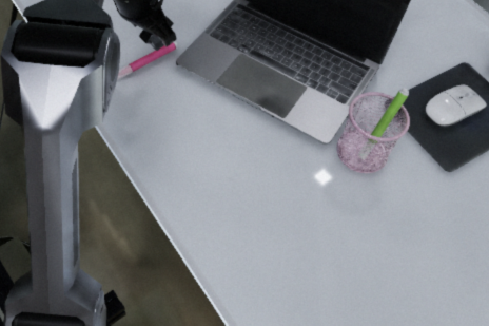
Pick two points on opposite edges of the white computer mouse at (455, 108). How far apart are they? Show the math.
Actual size ≈ 5.7 cm
Opposite edges: (446, 89), (462, 120)
Size in pixels = √((462 − 446)² + (120 − 89)²) = 35 px
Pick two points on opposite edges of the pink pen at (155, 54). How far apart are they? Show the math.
Actual size ≈ 9.3 cm
Opposite edges: (131, 67), (177, 43)
Size in pixels = √((177 − 131)² + (67 − 43)²) = 52 px
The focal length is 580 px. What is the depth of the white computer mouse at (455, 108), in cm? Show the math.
Depth = focal length × actual size ÷ size in pixels = 580 × 5.7 ÷ 35 = 94.5 cm
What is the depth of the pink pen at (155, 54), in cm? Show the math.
Depth = focal length × actual size ÷ size in pixels = 580 × 9.3 ÷ 52 = 103.7 cm
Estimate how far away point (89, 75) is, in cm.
50.8
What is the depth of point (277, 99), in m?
0.954
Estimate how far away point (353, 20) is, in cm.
99.3
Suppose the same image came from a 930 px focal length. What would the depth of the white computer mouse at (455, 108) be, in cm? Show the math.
Depth = focal length × actual size ÷ size in pixels = 930 × 5.7 ÷ 35 = 151.5 cm
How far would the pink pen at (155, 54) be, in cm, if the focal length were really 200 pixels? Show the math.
Depth = focal length × actual size ÷ size in pixels = 200 × 9.3 ÷ 52 = 35.8 cm
